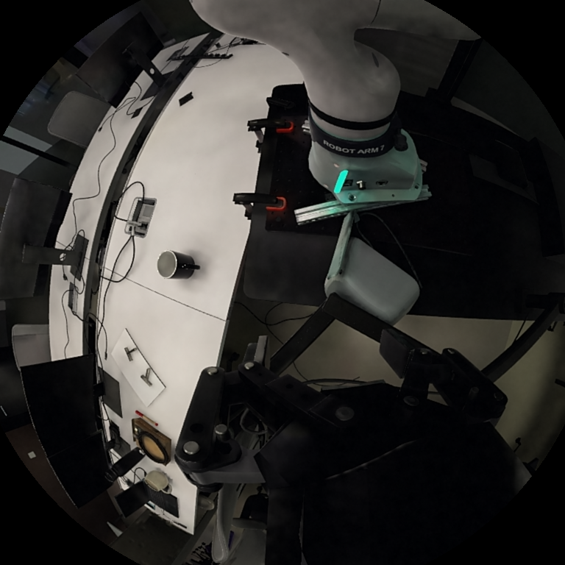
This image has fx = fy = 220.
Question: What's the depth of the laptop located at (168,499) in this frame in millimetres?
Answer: 680 mm

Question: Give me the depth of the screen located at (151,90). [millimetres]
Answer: 769 mm

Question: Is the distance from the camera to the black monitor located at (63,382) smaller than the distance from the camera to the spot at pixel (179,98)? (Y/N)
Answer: Y

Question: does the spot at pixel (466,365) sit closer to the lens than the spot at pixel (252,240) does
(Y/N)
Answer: Y

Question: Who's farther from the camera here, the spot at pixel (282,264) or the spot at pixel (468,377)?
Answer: the spot at pixel (282,264)

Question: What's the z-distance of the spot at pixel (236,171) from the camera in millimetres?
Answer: 636 mm

